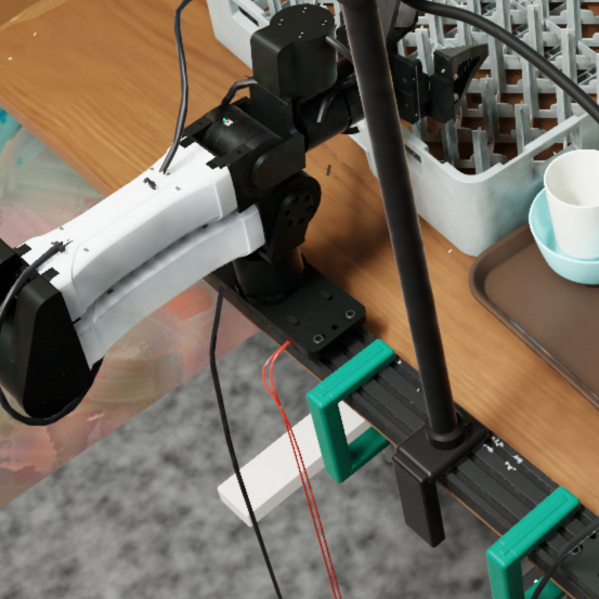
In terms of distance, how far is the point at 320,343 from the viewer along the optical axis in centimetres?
145.5

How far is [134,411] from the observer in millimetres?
2464

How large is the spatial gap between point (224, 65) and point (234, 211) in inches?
17.52

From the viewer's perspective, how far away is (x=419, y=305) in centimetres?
123.3

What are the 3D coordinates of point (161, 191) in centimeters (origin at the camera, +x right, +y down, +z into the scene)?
(-11.3, -8.9, 133.8)

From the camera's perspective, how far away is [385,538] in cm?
225.5

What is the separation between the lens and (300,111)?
1395mm

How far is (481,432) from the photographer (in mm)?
1377

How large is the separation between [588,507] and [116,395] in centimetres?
118.6

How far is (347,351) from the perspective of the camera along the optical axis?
1.484 metres

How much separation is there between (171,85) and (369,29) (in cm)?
79.2

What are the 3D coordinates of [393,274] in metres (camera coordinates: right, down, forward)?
(0.091, -0.024, 1.554)

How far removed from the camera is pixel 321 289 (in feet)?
4.911

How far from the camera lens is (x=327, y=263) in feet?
5.176

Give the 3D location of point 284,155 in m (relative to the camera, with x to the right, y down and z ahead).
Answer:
(-0.013, -0.123, 1.375)
